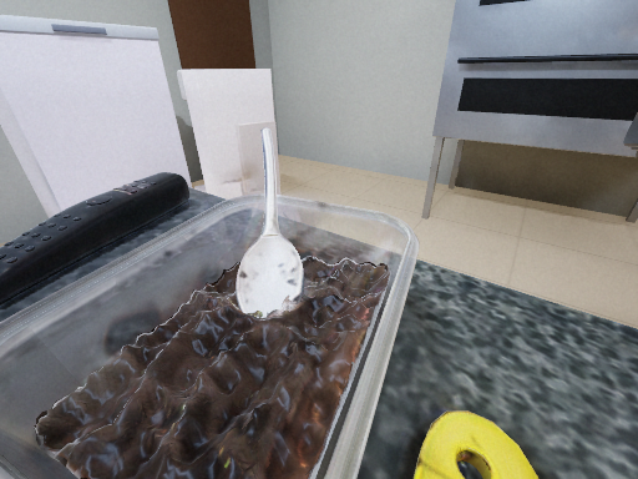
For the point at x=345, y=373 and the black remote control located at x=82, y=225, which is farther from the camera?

the black remote control located at x=82, y=225

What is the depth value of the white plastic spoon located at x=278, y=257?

~0.16 m

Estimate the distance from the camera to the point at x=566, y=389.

~0.14 m

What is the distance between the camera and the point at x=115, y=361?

~0.12 m

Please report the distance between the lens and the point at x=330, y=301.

~0.14 m

